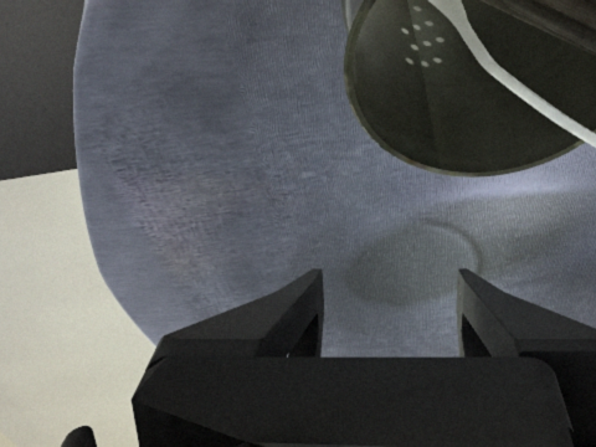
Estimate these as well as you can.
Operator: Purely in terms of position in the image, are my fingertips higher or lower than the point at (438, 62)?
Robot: Lower.
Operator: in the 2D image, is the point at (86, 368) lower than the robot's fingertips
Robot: Yes.
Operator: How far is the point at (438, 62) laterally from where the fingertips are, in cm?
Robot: Right: 1.8cm.
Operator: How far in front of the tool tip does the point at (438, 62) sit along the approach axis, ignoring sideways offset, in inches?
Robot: 3.4in.
